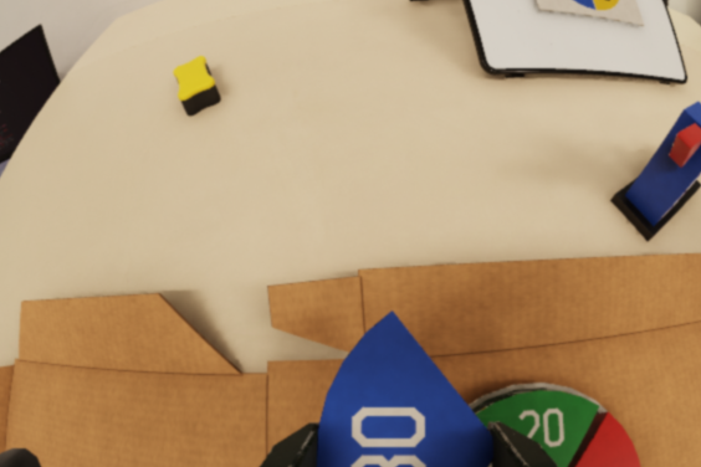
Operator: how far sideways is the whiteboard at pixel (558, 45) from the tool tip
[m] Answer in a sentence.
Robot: Seen from the wrist camera, the whiteboard at pixel (558, 45) is offset from the fingertips by 0.153 m to the right.
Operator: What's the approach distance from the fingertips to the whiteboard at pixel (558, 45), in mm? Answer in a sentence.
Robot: The along-axis distance from the fingertips to the whiteboard at pixel (558, 45) works out to 257 mm.
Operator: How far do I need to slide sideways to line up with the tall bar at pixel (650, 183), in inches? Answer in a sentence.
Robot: Seen from the wrist camera, the tall bar at pixel (650, 183) is offset from the fingertips by 6.4 in to the right.
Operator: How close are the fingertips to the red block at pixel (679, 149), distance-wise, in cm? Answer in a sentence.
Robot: The Euclidean distance from the gripper fingertips to the red block at pixel (679, 149) is 18.5 cm.
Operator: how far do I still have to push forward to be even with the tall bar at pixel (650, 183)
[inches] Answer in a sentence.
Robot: The along-axis distance from the fingertips to the tall bar at pixel (650, 183) works out to 4.8 in.
